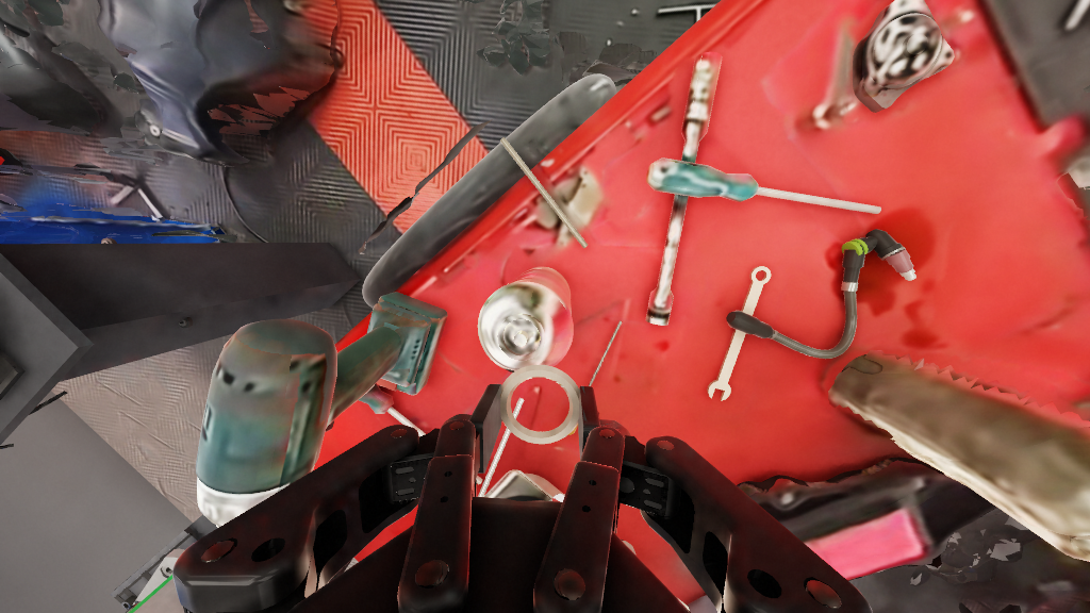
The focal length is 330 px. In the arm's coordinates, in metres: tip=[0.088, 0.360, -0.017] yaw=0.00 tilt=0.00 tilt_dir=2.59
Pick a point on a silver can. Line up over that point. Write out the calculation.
Silver can: pixel (527, 302)
Going straight down, the gripper lands at: (547, 361)
Offset right in the image ≈ -0.013 m
Offset up in the image ≈ 0.040 m
Image right, in the arm's axes = (cos(yaw), sin(yaw)) = (cos(0.00), sin(0.00)) = (1.000, 0.000)
Image up, in the arm's axes = (-sin(yaw), cos(yaw)) = (0.000, 1.000)
Move = offset right × image right + offset up × image up = -0.013 × (1.000, 0.000) + 0.040 × (0.000, 1.000) = (-0.013, 0.040) m
Goal = tip + move = (0.088, 0.360) + (-0.013, 0.040) = (0.075, 0.400) m
Distance to move = √((-0.013)² + 0.040²) = 0.042 m
Lined up to begin with (within 0.02 m)? 0.042 ≥ 0.02, so no
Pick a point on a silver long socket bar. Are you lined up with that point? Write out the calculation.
Silver long socket bar: pixel (703, 65)
Going straight down, the gripper lands at: (547, 361)
Offset right in the image ≈ 0.126 m
Offset up in the image ≈ 0.234 m
Image right, in the arm's axes = (cos(yaw), sin(yaw)) = (cos(0.00), sin(0.00)) = (1.000, 0.000)
Image up, in the arm's axes = (-sin(yaw), cos(yaw)) = (0.000, 1.000)
Move = offset right × image right + offset up × image up = 0.126 × (1.000, 0.000) + 0.234 × (0.000, 1.000) = (0.126, 0.234) m
Goal = tip + move = (0.088, 0.360) + (0.126, 0.234) = (0.214, 0.594) m
Distance to move = √(0.126² + 0.234²) = 0.266 m
Lined up (within 0.02 m)? 0.266 ≥ 0.02, so no
